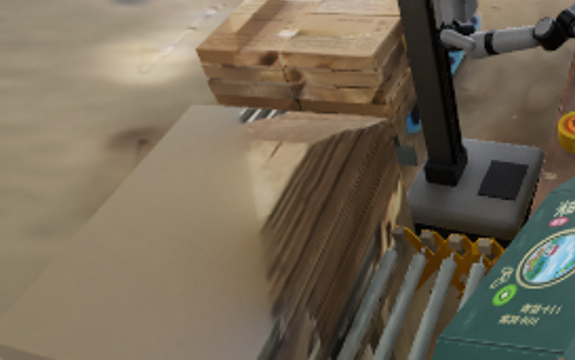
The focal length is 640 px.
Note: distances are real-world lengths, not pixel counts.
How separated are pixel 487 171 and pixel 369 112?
1.972 ft

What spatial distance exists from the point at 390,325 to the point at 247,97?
1.803 meters

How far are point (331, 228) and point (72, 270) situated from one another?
61.4cm

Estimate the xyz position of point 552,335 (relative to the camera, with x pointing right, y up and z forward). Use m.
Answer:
(0.404, -0.239, 0.935)

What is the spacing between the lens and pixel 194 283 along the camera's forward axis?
1433 millimetres

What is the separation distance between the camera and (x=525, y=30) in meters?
1.479

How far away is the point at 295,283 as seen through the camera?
4.409ft

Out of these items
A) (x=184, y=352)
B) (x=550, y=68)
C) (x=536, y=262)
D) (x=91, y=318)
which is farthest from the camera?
(x=550, y=68)

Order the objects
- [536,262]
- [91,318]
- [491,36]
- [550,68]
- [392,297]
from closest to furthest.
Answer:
[536,262], [91,318], [491,36], [392,297], [550,68]

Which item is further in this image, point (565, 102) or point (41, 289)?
point (565, 102)

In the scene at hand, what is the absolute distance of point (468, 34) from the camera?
1.639 m

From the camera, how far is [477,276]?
4.834 ft

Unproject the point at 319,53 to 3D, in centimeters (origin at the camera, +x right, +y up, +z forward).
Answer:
(13.5, 53.4, 269.1)

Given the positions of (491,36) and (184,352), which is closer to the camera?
(184,352)

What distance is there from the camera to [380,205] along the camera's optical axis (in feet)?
5.517

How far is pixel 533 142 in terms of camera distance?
2754 millimetres

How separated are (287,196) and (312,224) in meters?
0.125

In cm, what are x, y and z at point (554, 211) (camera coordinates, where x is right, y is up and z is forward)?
(54.4, -6.6, 124.1)

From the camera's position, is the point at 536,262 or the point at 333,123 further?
the point at 333,123

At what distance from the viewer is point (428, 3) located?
196.0cm

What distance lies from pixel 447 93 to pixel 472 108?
0.907 metres

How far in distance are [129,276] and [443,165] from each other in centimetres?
134.0

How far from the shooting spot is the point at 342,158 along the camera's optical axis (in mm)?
1596
